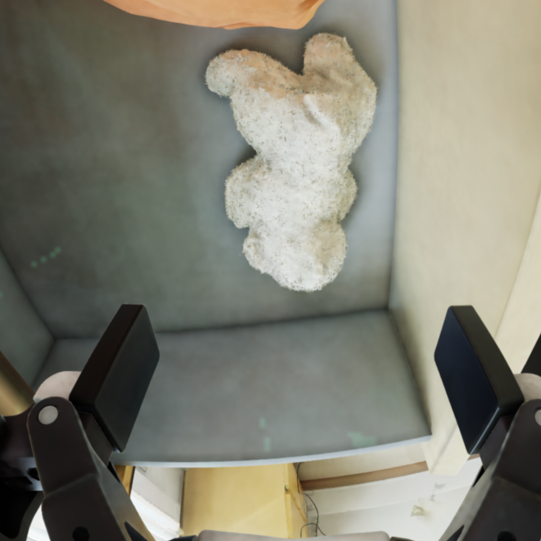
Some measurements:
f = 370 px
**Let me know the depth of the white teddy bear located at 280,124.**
20.2 cm

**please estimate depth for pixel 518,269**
13.1 cm

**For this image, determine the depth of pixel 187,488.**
140.8 cm

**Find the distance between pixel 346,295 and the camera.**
37.0 cm

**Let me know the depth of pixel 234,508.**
131.2 cm

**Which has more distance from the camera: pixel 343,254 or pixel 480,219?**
pixel 343,254

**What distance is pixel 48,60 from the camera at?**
22.3 cm

